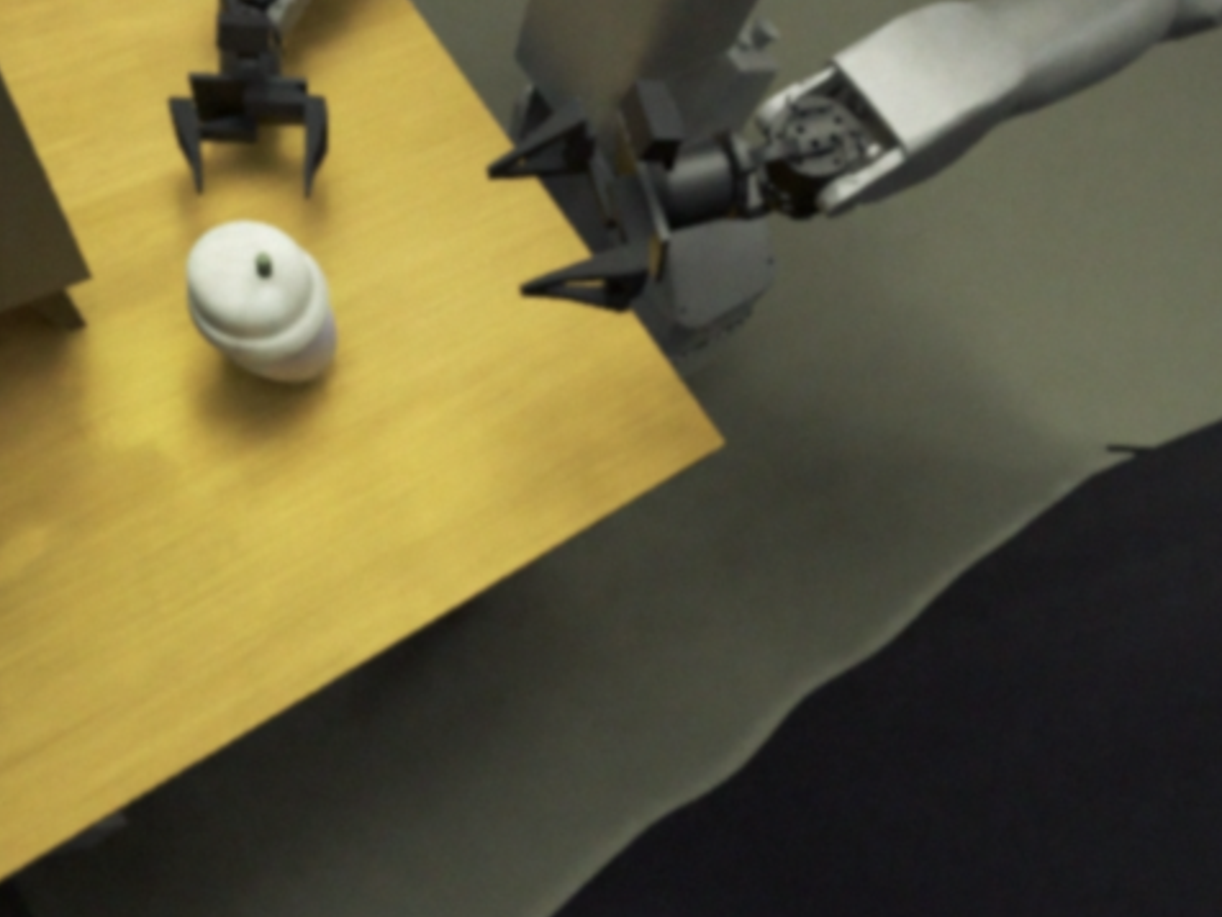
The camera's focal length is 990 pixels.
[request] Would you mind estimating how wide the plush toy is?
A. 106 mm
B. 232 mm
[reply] A. 106 mm
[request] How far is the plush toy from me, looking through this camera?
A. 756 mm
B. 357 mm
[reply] A. 756 mm
